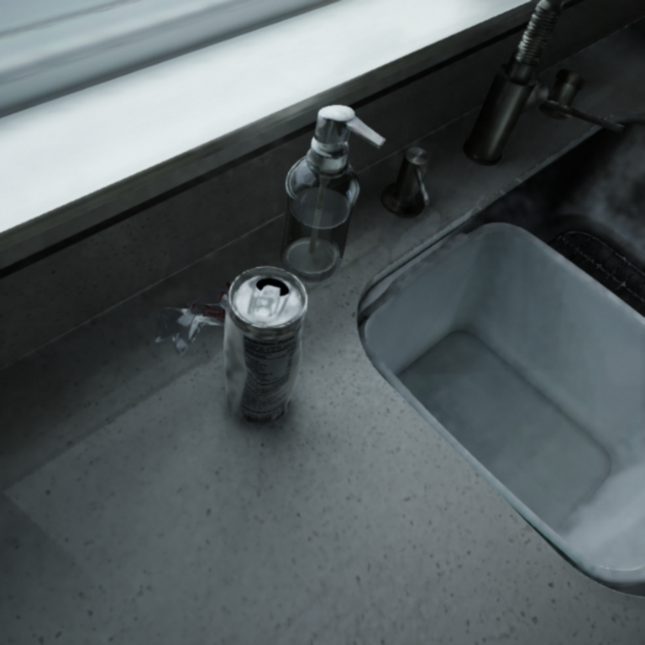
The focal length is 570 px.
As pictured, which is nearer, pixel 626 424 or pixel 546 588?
pixel 546 588

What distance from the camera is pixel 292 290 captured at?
40.5cm

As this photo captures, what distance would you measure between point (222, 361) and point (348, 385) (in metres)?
0.121

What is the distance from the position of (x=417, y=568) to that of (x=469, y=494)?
8.1 cm

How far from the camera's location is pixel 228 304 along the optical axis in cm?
39.4

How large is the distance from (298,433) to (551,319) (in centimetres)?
43.2

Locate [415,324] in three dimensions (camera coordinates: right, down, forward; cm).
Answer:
(12.2, 0.3, 75.2)

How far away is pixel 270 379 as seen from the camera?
430 mm

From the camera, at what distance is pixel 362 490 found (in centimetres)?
48.6

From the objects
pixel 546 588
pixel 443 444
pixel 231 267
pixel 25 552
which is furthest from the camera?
pixel 231 267

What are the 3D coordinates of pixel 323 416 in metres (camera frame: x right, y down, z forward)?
(0.001, 0.085, 0.520)

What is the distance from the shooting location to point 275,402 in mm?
470

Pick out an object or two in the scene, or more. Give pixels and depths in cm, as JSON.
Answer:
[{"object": "metal drink can", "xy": [258, 347], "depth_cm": 39.4}, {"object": "glass soap dispenser bottle", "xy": [328, 203], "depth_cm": 50.4}, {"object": "plastic wrapper", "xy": [168, 323], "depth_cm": 54.1}, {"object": "sink grid", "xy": [591, 236], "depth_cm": 102.8}]

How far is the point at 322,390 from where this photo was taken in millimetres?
534

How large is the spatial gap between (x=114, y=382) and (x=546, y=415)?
59.0cm

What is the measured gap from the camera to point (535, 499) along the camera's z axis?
0.737 m

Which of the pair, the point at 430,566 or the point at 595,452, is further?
the point at 595,452

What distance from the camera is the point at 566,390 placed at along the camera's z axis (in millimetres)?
798
